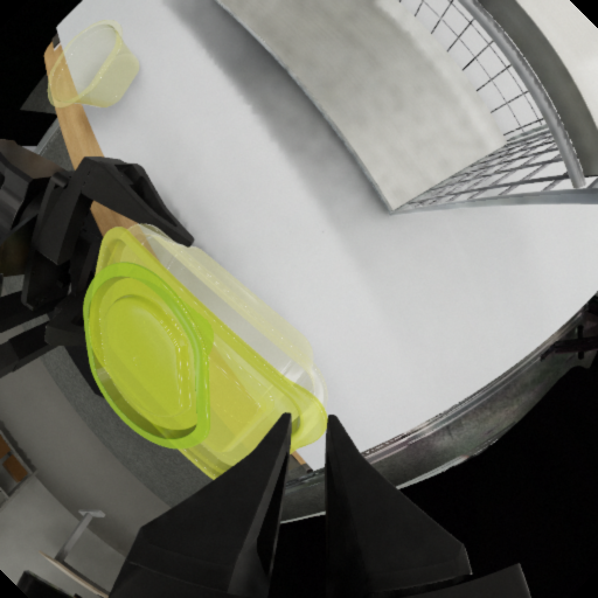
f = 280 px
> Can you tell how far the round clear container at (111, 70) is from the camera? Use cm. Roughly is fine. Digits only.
16
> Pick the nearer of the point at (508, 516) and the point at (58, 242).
point at (58, 242)
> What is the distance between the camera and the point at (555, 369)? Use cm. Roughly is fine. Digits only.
91
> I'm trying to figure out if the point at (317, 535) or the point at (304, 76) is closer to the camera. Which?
point at (304, 76)
